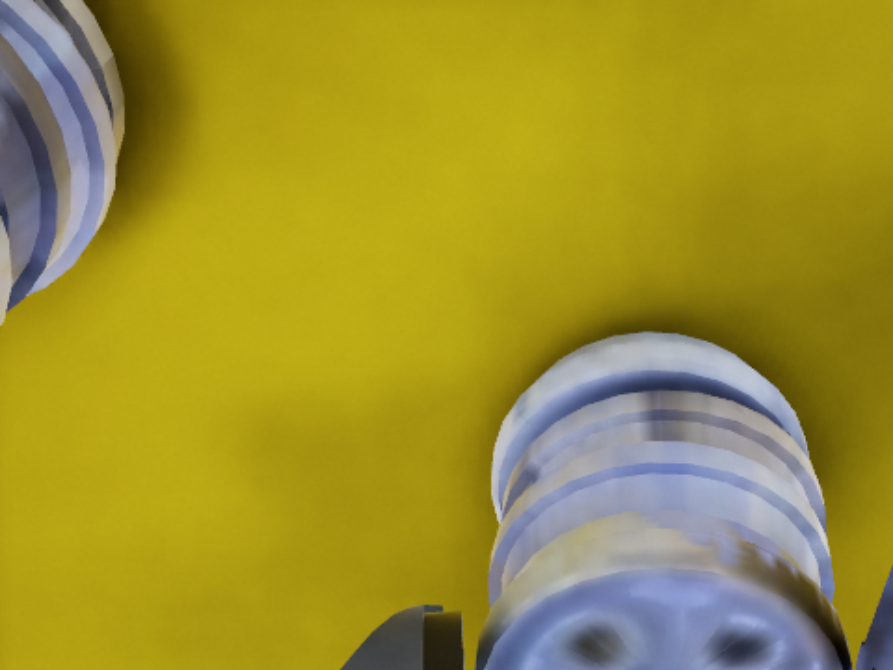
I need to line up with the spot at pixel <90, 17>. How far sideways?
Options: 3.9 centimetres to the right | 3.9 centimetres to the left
3.9 centimetres to the left
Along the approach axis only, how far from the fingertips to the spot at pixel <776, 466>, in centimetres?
1.0 centimetres
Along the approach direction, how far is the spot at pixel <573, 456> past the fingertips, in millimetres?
10 millimetres
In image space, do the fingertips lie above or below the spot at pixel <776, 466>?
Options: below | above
below
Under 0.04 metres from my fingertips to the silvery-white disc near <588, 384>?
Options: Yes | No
Yes
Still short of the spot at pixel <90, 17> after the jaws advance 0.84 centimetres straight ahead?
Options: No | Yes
Yes
